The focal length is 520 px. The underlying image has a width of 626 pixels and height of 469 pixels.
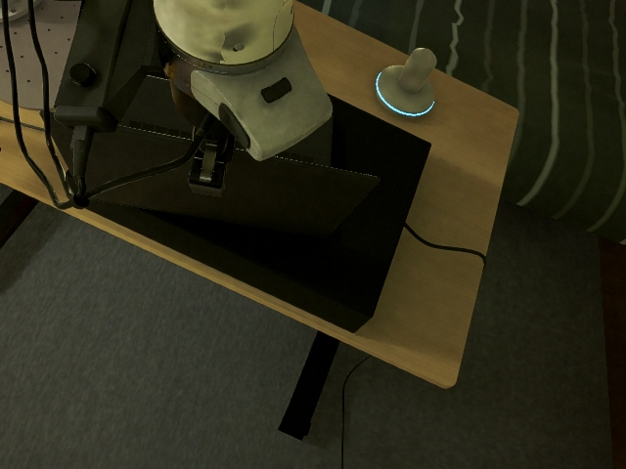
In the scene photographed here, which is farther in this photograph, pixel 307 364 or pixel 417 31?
pixel 417 31

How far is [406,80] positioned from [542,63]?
138.2 cm

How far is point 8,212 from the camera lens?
1604 millimetres

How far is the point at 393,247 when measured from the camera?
2.658ft

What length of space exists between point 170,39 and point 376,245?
21.23 inches

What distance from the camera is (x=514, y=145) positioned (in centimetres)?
190.4

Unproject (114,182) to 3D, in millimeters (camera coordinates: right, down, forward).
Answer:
(-132, -35, 350)

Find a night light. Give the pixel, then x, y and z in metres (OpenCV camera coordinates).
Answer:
(404, 86), at (0.179, -0.290, 1.028)

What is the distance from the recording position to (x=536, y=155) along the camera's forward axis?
1.914m

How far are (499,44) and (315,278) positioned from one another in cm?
174.6

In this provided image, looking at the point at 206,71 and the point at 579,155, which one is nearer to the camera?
the point at 206,71

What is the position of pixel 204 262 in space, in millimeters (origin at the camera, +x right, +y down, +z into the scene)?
(-166, 43, 807)

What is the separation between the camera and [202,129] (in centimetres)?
36.5

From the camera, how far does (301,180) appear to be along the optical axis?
57.4 centimetres

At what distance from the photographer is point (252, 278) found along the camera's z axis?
0.792 m

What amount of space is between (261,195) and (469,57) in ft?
5.450

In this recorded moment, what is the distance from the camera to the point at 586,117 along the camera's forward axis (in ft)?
6.649

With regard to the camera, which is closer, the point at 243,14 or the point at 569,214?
the point at 243,14
